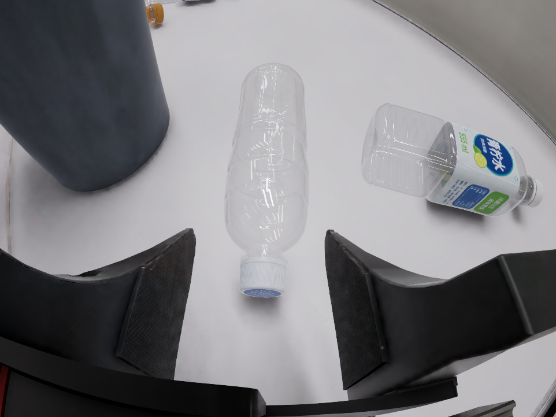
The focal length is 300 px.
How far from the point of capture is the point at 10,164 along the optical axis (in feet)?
0.92

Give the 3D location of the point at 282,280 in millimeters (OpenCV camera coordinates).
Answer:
(3, 46, 186)

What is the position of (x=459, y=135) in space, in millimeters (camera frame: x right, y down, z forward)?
(156, -62, 219)

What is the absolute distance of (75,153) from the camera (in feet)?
0.68

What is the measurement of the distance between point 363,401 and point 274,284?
12.1 centimetres

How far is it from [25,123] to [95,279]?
197mm

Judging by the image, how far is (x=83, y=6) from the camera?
0.13 m

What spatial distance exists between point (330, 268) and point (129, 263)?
0.278ft

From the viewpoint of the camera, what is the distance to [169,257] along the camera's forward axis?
10.5cm

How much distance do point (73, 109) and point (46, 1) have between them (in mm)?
86

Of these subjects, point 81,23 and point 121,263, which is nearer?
point 121,263

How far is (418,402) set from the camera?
0.06m

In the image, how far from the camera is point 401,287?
0.207 feet

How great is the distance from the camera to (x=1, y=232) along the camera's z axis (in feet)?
0.76

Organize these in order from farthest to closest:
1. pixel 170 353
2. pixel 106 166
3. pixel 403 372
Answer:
pixel 106 166, pixel 170 353, pixel 403 372

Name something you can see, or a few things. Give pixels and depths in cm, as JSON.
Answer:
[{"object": "clear plastic bottle", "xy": [424, 158], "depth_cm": 21.3}]

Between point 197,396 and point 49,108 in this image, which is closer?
point 197,396

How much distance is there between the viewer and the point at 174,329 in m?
0.11
